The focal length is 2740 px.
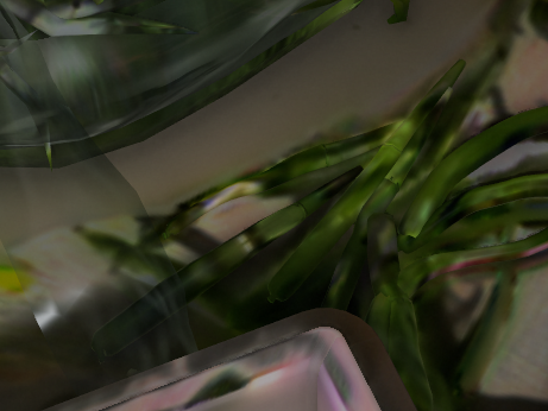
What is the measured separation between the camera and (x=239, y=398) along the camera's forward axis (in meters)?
0.96

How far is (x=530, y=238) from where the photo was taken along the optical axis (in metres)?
1.27

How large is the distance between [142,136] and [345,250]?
11.4 cm

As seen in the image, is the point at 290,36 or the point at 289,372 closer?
the point at 289,372

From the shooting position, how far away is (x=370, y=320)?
4.101 feet

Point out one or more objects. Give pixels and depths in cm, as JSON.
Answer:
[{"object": "green pepper", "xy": [447, 178], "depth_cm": 128.1}]

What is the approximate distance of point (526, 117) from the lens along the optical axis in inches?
51.48

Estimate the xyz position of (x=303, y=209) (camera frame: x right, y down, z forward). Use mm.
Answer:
(14, 2, 1285)

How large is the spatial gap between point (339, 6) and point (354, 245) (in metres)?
0.13

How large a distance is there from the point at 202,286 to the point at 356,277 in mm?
71

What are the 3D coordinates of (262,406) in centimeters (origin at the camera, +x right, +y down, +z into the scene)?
(-0.4, 7.1, 96.8)

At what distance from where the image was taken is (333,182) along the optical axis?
1297 millimetres

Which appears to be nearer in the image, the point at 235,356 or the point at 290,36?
the point at 235,356

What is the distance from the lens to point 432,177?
4.202ft

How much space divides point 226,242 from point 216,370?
12.47 inches

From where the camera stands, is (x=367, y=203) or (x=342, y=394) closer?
(x=342, y=394)

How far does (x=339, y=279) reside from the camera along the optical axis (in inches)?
49.73

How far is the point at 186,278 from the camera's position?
1.26 meters
